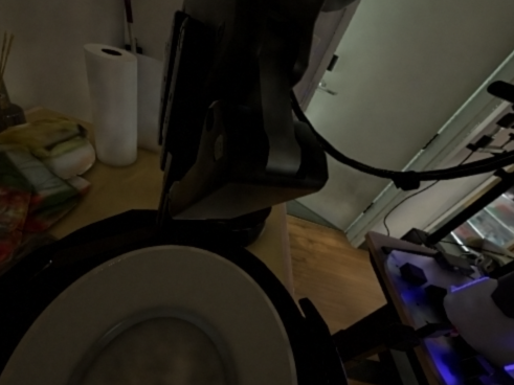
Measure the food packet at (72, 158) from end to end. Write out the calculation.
Actual size: about 12.6 cm
Edge pixels: (50, 169), (93, 148)
Apparent size = sqrt((93 - 50)^2 + (169 - 148)^2) = 48 px
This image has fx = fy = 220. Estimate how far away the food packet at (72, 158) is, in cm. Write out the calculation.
Depth = focal length * actual size / apparent size = 220 * 12.6 / 48 = 57.8 cm
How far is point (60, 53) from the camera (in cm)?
81.4
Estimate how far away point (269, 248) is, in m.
0.590
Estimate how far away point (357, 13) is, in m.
1.397
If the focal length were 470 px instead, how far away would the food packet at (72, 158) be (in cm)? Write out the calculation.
Depth = focal length * actual size / apparent size = 470 * 12.6 / 48 = 123.4 cm
